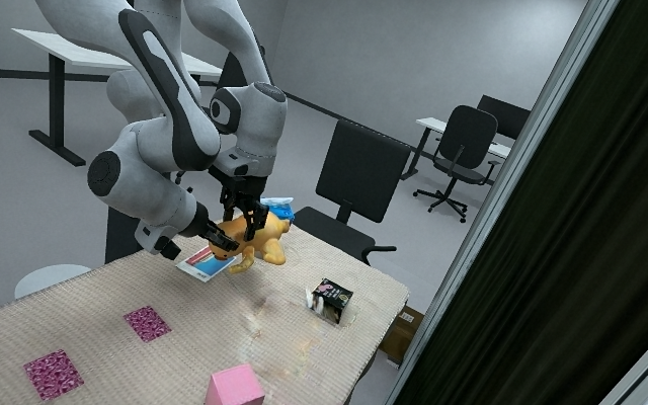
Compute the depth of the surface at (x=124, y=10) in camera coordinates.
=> 54.4 cm.
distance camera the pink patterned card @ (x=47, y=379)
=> 61.1 cm.
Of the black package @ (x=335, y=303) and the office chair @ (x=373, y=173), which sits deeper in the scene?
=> The office chair.
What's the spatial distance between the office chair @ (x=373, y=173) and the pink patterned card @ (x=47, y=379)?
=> 149.8 cm.
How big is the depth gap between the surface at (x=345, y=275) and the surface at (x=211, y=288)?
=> 21.9 cm.
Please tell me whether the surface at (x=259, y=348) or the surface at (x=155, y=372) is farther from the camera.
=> The surface at (x=259, y=348).
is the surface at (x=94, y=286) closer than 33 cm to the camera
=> Nope.
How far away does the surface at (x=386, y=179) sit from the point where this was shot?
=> 184.6 cm.
